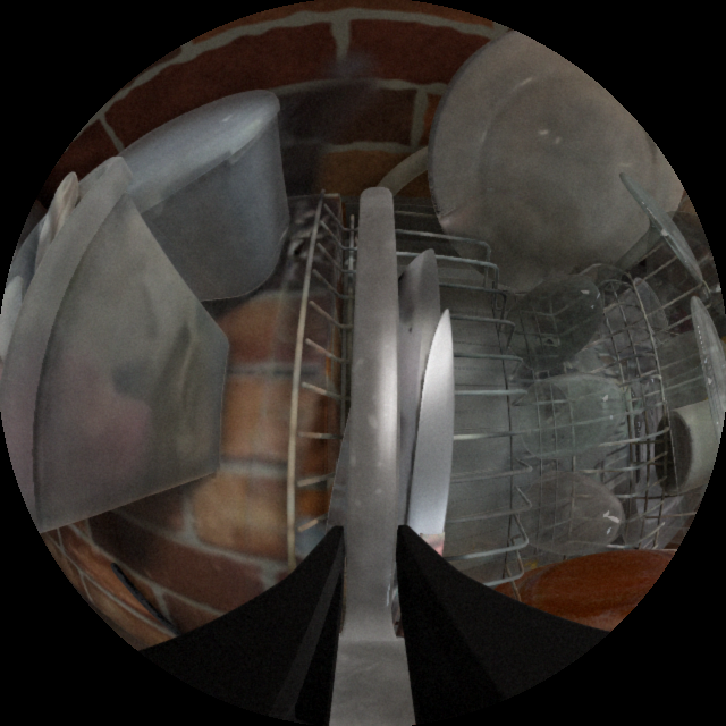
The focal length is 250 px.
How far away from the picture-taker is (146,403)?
7.3 centimetres

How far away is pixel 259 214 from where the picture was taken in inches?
4.96

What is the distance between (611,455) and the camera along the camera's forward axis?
188 millimetres

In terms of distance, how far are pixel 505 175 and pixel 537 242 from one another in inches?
3.15

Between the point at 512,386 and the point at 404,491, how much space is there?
0.17m

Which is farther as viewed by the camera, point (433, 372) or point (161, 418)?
point (433, 372)

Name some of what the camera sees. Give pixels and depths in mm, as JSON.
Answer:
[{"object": "kitchen knife", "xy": [436, 436], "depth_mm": 119}, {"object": "wire dish rack", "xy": [488, 477], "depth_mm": 115}, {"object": "plastic storage tub", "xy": [120, 394], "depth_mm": 58}, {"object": "drinking glass", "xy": [580, 507], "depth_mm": 103}]

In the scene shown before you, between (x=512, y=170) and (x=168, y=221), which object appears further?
(x=512, y=170)

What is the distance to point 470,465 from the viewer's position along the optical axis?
0.20 metres

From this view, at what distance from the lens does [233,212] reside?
10.6cm

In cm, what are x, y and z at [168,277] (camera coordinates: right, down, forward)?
(-8.5, -3.8, 8.3)

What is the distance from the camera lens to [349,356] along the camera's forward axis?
0.17 meters

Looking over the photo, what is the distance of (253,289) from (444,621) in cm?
20.6

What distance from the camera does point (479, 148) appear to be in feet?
0.35

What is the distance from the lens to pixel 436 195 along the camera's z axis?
0.14m

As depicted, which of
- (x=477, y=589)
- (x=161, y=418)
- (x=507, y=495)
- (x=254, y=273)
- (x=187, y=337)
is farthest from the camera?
(x=507, y=495)

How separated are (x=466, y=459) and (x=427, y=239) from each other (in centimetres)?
23.7

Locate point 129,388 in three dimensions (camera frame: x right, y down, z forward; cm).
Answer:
(-8.4, 0.9, 6.3)
